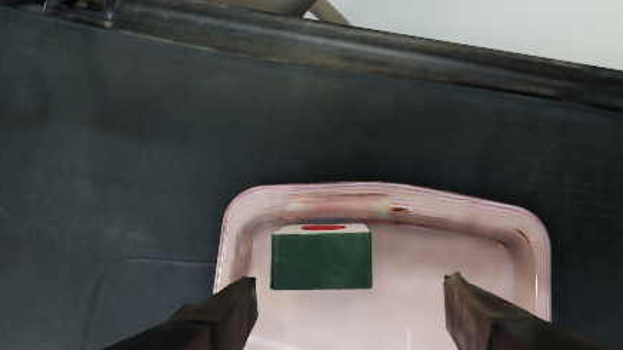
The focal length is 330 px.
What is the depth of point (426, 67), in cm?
17.2
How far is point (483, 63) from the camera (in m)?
0.173
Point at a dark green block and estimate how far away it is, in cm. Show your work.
Pixel: (353, 270)
Endpoints: (271, 257), (371, 257)
Size in the image = 371 - 271 = 100 px
Real size ~ 3.6 cm
Depth = focal length * real size / size in the image = 330 * 3.6 / 100 = 11.9 cm
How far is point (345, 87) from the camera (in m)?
0.169
